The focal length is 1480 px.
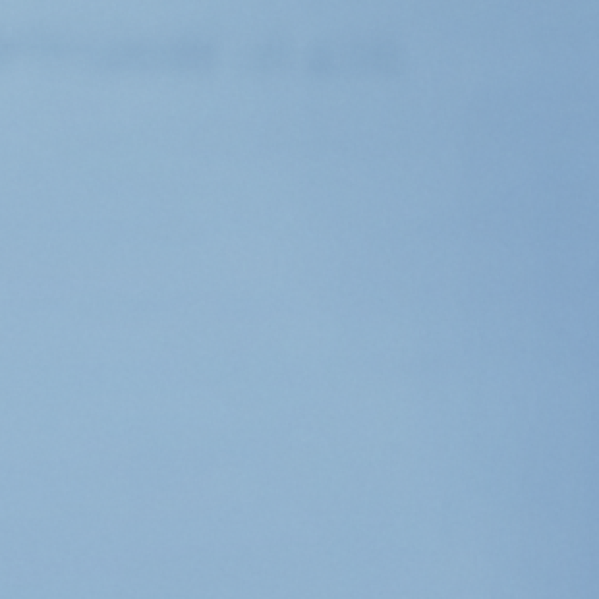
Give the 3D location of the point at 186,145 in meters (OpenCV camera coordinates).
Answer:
(-0.006, -0.008, 0.077)

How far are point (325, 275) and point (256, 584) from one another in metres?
0.016

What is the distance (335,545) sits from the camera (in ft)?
0.223

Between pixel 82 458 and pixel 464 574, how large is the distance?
0.73 inches

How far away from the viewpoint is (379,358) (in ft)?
0.237

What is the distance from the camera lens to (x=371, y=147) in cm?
7.7

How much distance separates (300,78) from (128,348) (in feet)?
0.059

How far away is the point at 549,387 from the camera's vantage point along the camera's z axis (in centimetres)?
7.2

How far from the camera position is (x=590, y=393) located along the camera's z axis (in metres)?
0.072

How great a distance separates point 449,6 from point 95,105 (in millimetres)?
20

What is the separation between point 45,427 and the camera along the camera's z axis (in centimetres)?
7.0

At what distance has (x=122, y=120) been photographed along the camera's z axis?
78mm

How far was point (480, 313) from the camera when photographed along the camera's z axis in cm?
7.3

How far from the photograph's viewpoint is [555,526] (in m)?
0.069

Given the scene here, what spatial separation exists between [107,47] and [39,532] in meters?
0.027

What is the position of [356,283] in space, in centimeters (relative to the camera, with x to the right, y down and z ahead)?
(0.3, -0.1, 7.4)

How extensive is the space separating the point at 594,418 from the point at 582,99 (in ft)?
0.059

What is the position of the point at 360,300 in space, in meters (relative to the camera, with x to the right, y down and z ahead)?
(0.003, 0.000, 0.074)
